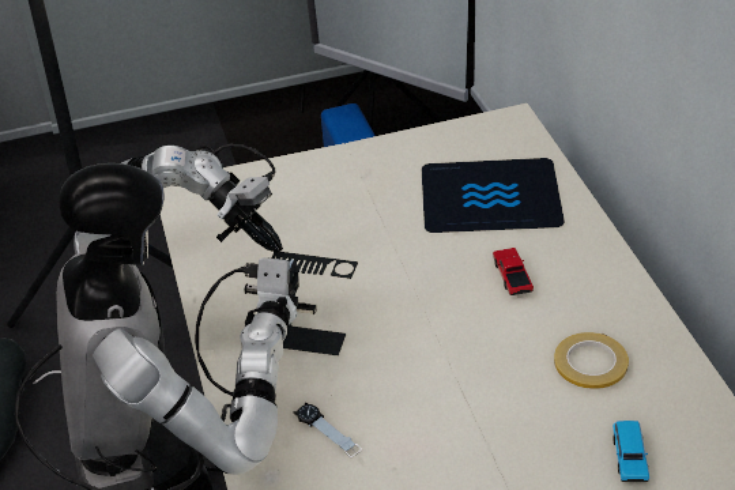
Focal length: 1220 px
Prompt: How wide does the hand have to open to take the yellow tape roll?
Response: 0.12 m.

Prompt: nearer the camera? the blue toy car at column 634, row 460 or the red toy car at column 512, row 263
Response: The blue toy car.

Prompt: the black pole at column 53, row 89 vs the yellow tape roll, which is further away
Response: The black pole.

Prompt: How far from the camera would you say the black stand at column 323, row 342 is?
Response: 2.06 m.

